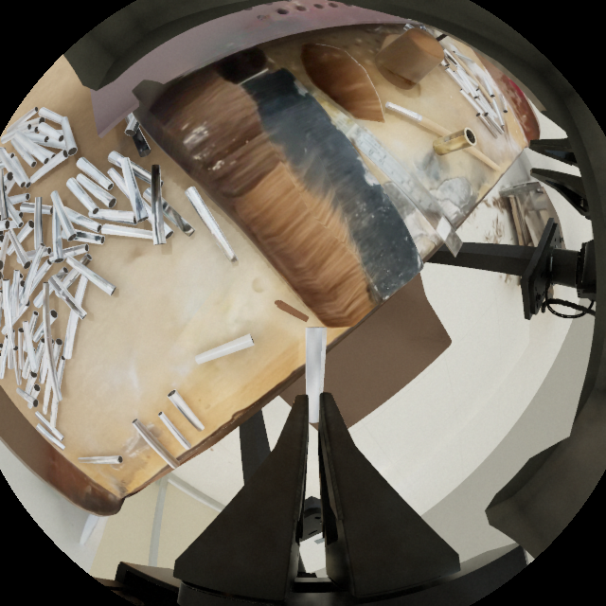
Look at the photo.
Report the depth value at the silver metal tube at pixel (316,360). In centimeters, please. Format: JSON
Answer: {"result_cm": 9.1}
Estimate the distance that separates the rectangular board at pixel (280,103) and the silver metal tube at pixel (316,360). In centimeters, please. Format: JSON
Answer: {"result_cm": 13.6}
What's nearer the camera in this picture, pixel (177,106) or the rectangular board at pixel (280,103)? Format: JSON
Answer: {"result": "pixel (177,106)"}
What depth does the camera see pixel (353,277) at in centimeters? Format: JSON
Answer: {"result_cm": 14.5}
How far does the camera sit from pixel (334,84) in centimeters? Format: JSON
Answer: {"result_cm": 12.3}
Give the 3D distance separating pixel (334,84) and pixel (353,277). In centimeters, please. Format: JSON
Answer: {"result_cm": 14.8}
